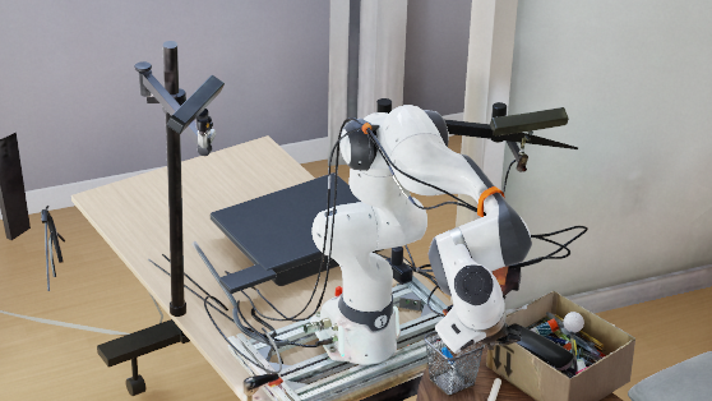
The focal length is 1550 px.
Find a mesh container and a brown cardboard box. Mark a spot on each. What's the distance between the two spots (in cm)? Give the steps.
Mesh container: pixel (452, 381), depth ≈ 313.6 cm
Brown cardboard box: pixel (571, 399), depth ≈ 307.1 cm
Difference in the image plane ≈ 23.1 cm
Depth difference = 313.6 − 307.1 = 6.5 cm
Straight-line distance = √(difference in the image plane² + depth difference²) = √(23.1² + 6.5²) = 24.0 cm
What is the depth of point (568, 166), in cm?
465.5
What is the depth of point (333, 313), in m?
3.526
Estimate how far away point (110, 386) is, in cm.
468.0
